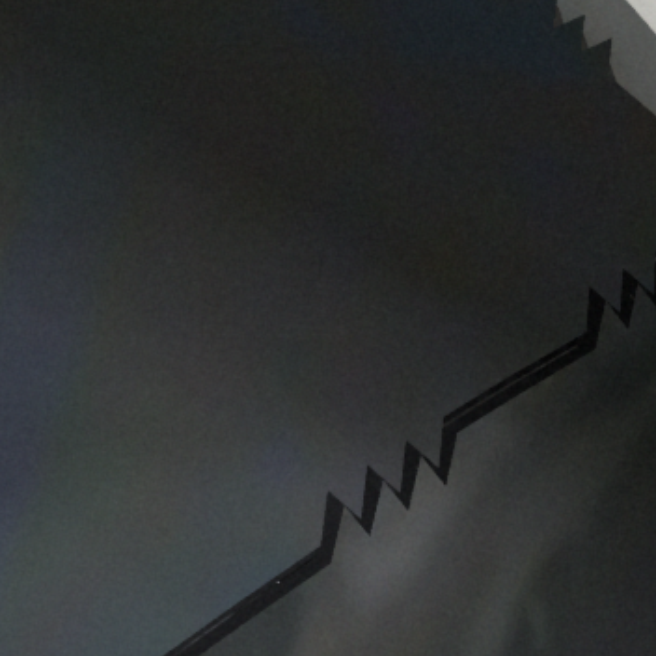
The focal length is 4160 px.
**I'd like to know the distance between the point at (x=451, y=295) and the point at (x=235, y=433).
[a] 107 millimetres
[b] 52 millimetres**
[b]

**Let me know the depth of the point at (x=451, y=295).
[a] 1315 millimetres
[b] 300 millimetres
[c] 491 millimetres
[d] 803 millimetres**
[d]

**depth from camera for the point at (x=235, y=433)
[a] 547 millimetres
[b] 785 millimetres**
[b]

**I need to know: is the point at (x=328, y=79) over 1700 millimetres from the camera?
[a] No
[b] Yes**
[a]

**What distance is the point at (x=43, y=6) from the camera at?
[a] 808 millimetres
[b] 1588 millimetres**
[a]

**Work out how far the point at (x=133, y=140) is from the camera's viewpoint.
[a] 428 millimetres
[b] 229 millimetres
[c] 122 millimetres
[d] 802 millimetres**
[d]

**What's the straight distance from the point at (x=328, y=79) over to the point at (x=133, y=140)?
[a] 91 millimetres
[b] 42 millimetres
[c] 437 millimetres
[d] 200 millimetres**
[b]

